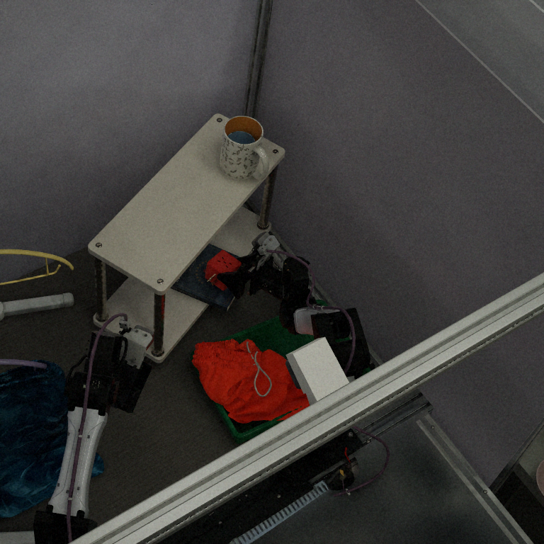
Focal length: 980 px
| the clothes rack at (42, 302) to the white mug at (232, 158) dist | 60 cm |
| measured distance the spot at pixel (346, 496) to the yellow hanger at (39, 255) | 86 cm |
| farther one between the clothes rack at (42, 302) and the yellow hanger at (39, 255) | the clothes rack |
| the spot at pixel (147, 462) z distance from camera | 219 cm |
